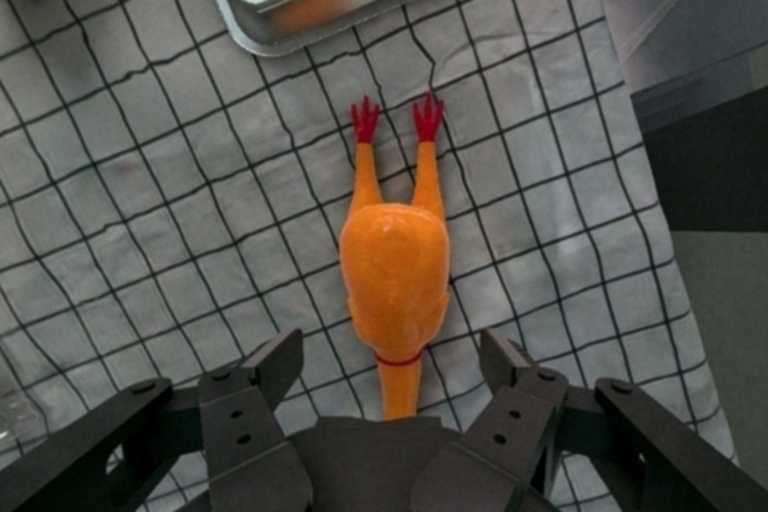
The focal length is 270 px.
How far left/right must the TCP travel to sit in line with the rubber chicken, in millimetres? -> 1 mm right
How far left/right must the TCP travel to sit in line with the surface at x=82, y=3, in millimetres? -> 232 mm left
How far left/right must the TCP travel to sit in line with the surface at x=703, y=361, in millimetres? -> 257 mm right
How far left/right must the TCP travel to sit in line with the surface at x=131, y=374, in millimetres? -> 234 mm left
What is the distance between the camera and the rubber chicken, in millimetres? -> 145 mm
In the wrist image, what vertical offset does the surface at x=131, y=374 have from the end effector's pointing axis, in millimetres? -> 72 mm down
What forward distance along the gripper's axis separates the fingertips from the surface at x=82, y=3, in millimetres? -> 93 mm
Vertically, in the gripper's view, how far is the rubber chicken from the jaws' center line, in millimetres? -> 46 mm up
